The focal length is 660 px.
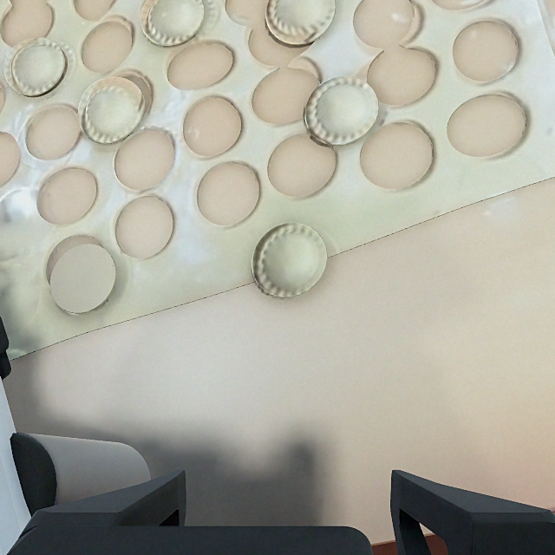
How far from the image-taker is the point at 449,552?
14.9cm

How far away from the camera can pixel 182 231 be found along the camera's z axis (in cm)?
42.0

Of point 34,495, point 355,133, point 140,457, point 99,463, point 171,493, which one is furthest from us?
point 355,133

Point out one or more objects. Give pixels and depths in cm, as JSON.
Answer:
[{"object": "pale round fluted disc", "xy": [300, 252], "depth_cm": 38.6}, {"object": "pale dough sheet", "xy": [28, 251], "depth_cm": 44.3}]

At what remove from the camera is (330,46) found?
43.2cm

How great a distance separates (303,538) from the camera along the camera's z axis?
129mm

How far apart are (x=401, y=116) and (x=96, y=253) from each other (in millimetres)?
209

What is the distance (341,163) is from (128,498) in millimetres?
291

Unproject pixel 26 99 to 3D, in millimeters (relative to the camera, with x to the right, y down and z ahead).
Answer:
(-183, -130, 481)

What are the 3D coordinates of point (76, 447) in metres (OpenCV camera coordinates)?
(-0.083, 0.070, 0.271)

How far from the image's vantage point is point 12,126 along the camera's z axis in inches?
18.77

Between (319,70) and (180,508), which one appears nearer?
(180,508)

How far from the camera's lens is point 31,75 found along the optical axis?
0.473 m

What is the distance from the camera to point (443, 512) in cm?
15.3

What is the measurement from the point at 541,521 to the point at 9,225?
15.85 inches

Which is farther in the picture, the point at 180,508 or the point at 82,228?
the point at 82,228

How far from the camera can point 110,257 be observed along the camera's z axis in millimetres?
417

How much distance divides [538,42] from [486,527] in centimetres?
34.9
